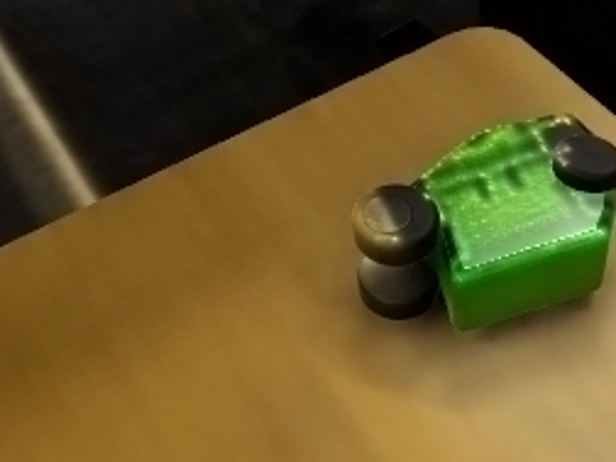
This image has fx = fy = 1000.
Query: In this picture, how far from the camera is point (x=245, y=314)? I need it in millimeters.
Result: 276 mm
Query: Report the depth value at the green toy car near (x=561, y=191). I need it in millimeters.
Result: 249 mm
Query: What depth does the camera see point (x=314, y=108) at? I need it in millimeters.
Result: 330 mm
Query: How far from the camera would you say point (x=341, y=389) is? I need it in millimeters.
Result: 253 mm
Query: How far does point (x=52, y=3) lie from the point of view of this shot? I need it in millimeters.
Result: 1752 mm
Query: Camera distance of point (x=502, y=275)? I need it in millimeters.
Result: 238 mm
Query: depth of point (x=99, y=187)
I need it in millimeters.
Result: 1425 mm
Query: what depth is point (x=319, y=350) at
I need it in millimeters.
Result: 263 mm
